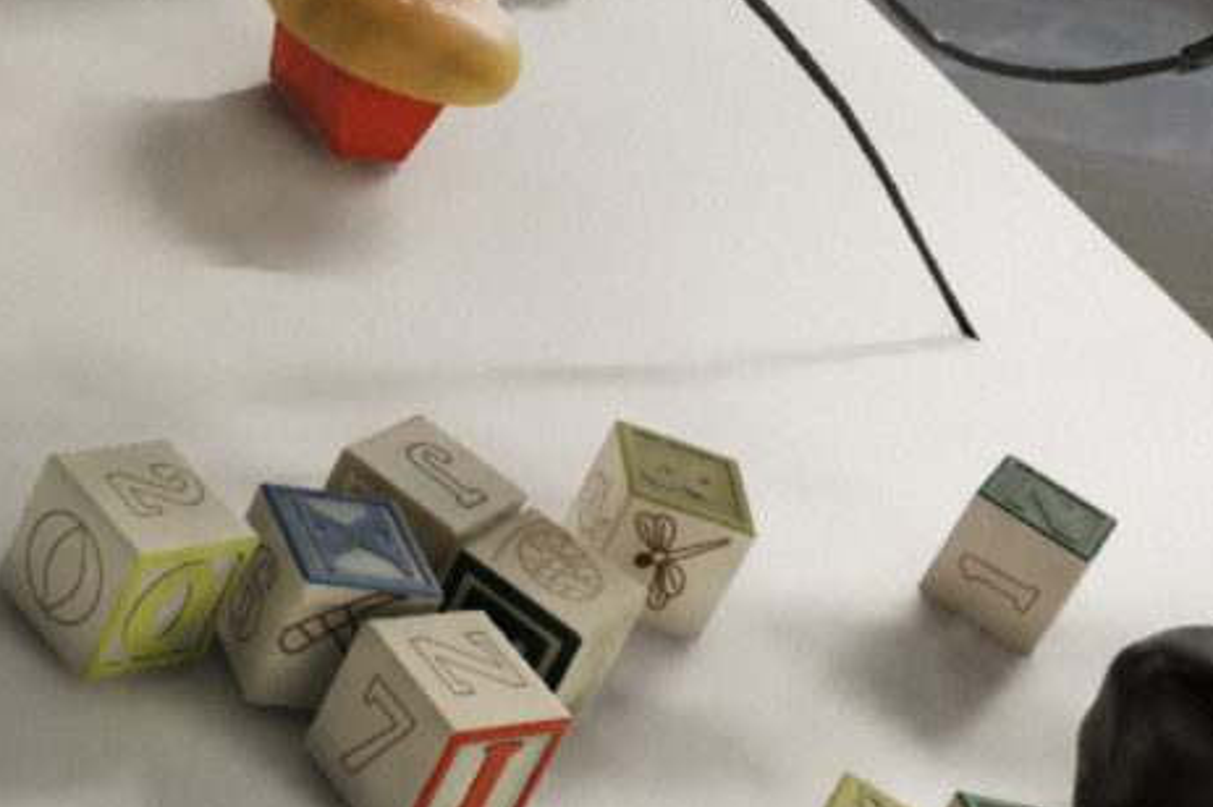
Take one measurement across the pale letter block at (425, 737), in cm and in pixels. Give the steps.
Physical size ≈ 4.1 cm
Opposite edges: (348, 803), (521, 657)
Apparent size = sqrt((521 - 348)^2 + (803 - 657)^2) = 226 px
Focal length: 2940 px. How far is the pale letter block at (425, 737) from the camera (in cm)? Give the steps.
Depth = focal length * physical size / apparent size = 2940 * 4.1 / 226 = 53.3 cm
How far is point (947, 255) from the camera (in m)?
0.877
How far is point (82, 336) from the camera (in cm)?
64.1
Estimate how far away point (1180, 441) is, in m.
0.826
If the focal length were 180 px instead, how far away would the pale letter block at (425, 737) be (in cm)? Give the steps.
Depth = focal length * physical size / apparent size = 180 * 4.1 / 226 = 3.3 cm
